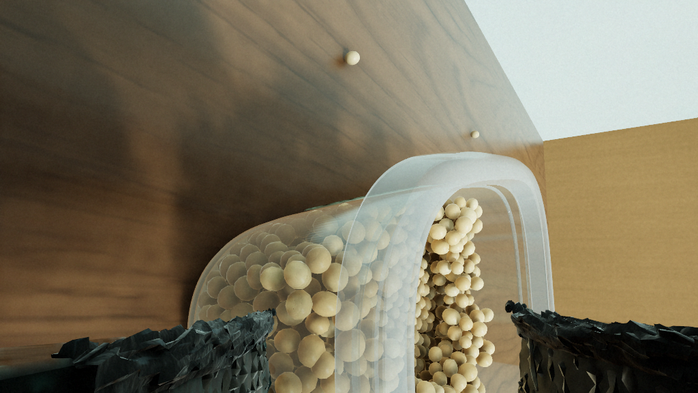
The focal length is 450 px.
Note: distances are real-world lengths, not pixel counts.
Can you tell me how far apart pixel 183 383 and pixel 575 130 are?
691 millimetres

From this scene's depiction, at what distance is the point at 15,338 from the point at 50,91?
5.3 centimetres

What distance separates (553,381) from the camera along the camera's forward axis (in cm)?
6.5

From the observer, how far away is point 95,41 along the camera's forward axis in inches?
4.26

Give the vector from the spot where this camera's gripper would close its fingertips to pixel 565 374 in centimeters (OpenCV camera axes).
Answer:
(2.2, -0.2, -1.6)

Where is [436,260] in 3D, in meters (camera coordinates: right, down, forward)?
(0.041, 0.030, 0.210)

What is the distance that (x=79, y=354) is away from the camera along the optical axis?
2.6cm

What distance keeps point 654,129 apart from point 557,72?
224 mm

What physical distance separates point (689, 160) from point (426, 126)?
48.9 centimetres

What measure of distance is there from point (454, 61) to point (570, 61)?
0.633 ft

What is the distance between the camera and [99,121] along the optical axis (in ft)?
0.354

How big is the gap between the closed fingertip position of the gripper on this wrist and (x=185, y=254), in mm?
73

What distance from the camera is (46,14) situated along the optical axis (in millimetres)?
99

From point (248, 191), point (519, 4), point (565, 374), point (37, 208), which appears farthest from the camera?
point (519, 4)

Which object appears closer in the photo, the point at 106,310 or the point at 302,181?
the point at 106,310

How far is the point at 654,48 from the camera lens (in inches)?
16.94

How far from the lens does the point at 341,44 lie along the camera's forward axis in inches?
8.03

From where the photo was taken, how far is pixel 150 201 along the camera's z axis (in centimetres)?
11.8

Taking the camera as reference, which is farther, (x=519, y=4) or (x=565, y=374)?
(x=519, y=4)

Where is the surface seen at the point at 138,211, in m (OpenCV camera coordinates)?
(-0.054, 0.004, 0.115)

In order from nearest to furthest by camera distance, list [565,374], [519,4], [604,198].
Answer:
[565,374] → [519,4] → [604,198]

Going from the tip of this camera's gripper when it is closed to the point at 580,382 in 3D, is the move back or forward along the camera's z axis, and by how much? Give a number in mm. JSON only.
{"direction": "back", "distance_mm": 20}

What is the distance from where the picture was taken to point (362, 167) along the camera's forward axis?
21.3 centimetres

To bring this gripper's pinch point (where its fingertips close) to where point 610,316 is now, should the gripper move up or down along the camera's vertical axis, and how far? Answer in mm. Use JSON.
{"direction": "down", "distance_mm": 141}

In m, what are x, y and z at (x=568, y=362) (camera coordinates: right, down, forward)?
(0.030, 0.022, 0.060)

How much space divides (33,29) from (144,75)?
2.6 centimetres

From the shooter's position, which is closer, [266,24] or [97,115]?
[97,115]
